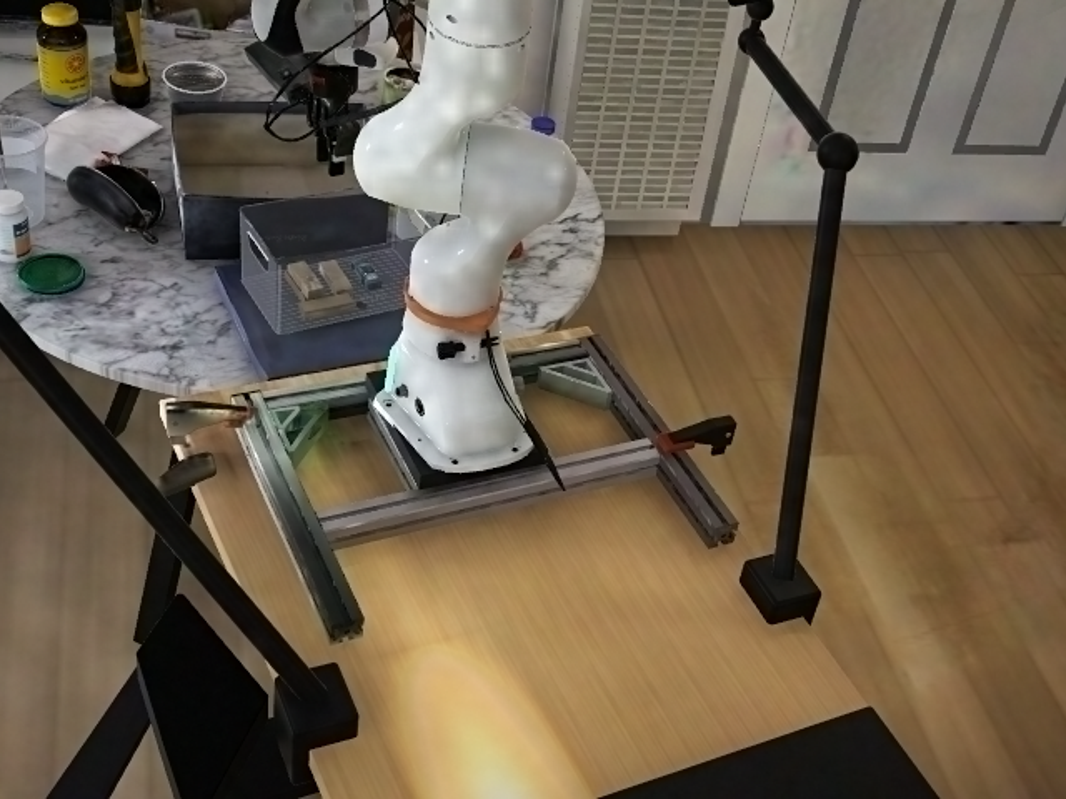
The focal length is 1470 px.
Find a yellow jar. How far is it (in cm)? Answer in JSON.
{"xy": [67, 65], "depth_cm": 243.9}
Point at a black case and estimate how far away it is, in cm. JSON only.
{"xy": [109, 192], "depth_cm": 220.0}
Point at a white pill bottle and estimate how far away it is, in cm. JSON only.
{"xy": [10, 240], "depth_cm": 212.2}
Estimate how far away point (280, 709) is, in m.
1.547
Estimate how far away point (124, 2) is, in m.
2.403
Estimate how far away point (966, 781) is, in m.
2.651
